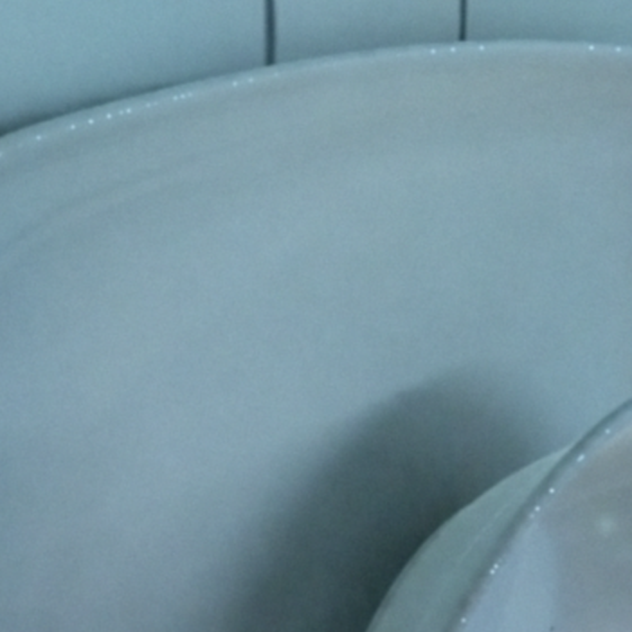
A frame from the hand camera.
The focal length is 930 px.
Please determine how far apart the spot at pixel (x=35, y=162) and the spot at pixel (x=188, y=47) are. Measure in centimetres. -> 4.8 cm.
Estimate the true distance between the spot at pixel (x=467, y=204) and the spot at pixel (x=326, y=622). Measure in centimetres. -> 8.7 cm.
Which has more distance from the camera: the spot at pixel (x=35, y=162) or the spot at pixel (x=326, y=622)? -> The spot at pixel (x=326, y=622).
